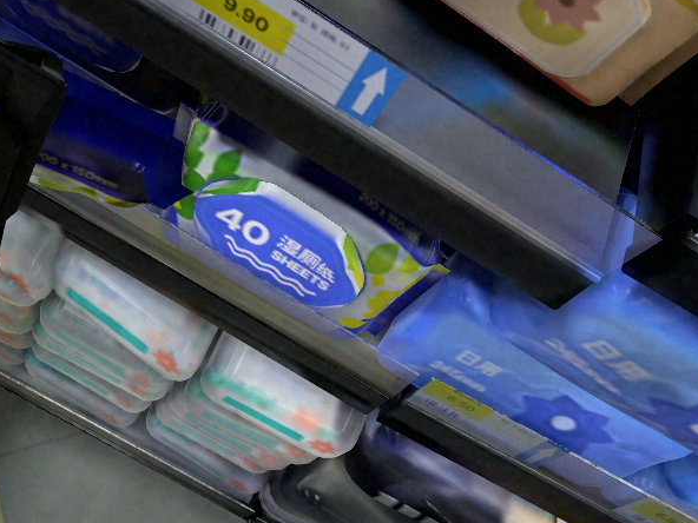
Query: Give me the range from the camera to point <394, 265>. (in centimetres) Tell me briefly.
Result: 43.9 centimeters or so.
Query: Let me know how far beyond point <535, 311> point <130, 291> sits along the viewing direction. (in centimetres) Tell me briefly.
Result: I'd say 13.4 centimeters.
Query: What distance is point <550, 25> from the camera at? (in centimetres) Tell me briefly.
Result: The depth is 33.9 centimeters.
Query: How far back from the lens is point <41, 19>? (in centimetres) Tell me briefly.
Result: It's about 46.2 centimeters away.
Query: Let me know the depth of point <367, 416>. (in centimetres) Tell me briefly.
Result: Somewhere near 58.0 centimeters.
